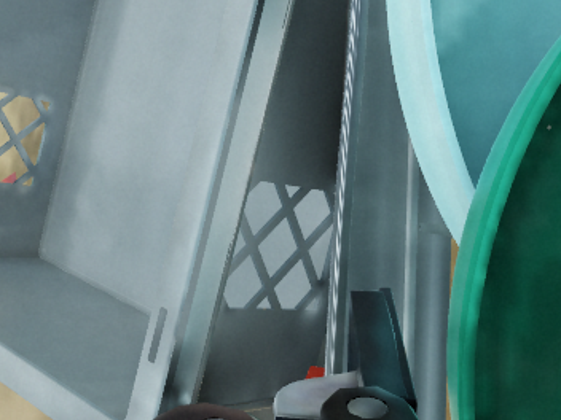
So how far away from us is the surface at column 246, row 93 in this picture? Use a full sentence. Measured from the camera, the surface at column 246, row 93 is 39.3 cm away.
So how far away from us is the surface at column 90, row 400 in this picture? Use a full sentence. Measured from the camera, the surface at column 90, row 400 is 42.1 cm away.
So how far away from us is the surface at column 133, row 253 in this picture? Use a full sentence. Measured from the camera, the surface at column 133, row 253 is 59.1 cm away.
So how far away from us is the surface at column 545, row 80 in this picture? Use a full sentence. Measured from the camera, the surface at column 545, row 80 is 17.4 cm away.
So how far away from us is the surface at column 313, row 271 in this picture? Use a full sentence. Measured from the camera, the surface at column 313, row 271 is 45.5 cm away.
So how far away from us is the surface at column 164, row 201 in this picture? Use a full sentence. Measured from the camera, the surface at column 164, row 201 is 57.5 cm away.
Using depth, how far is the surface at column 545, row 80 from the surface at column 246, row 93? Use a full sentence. The 3D distance between the surface at column 545, row 80 and the surface at column 246, row 93 comes to 22.9 cm.
